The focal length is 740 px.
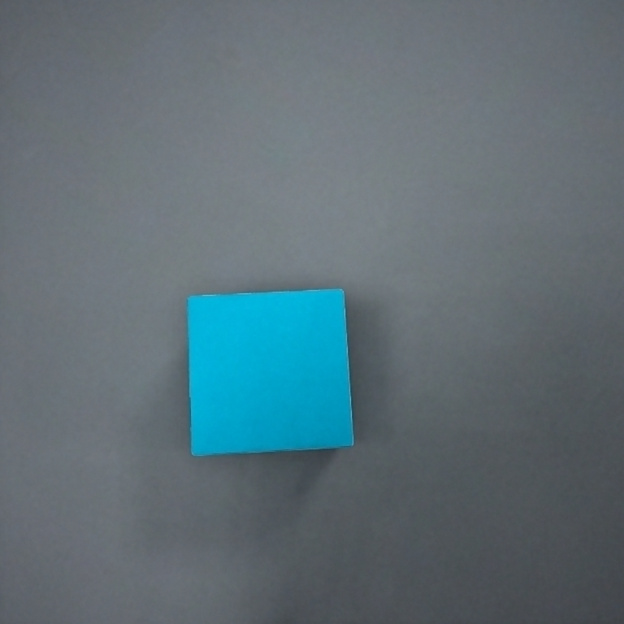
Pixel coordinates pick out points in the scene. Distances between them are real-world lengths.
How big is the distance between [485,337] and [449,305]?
0.01 m

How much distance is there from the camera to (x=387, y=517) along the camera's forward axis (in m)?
0.22

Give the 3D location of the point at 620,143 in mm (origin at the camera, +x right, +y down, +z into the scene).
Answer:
(101, -55, 242)

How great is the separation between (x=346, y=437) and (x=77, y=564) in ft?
0.30

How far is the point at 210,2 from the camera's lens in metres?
0.24

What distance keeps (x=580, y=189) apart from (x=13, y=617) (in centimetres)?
21.4

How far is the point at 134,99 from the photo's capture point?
0.24 m

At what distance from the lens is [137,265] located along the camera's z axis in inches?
9.00

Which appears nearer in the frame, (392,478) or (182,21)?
(392,478)

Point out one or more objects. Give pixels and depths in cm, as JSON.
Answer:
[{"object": "blue cube", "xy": [249, 367], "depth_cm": 18.4}]

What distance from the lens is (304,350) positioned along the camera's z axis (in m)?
0.18

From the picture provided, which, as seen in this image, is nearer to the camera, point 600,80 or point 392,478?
point 392,478

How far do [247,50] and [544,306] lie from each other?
12.6 centimetres

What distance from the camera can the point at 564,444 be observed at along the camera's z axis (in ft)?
0.73

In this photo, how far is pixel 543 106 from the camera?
0.797ft

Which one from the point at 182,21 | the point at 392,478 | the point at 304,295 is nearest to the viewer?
the point at 304,295

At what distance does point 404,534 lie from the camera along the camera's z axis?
0.22 metres

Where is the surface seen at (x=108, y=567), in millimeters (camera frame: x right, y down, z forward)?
(-58, 73, 213)
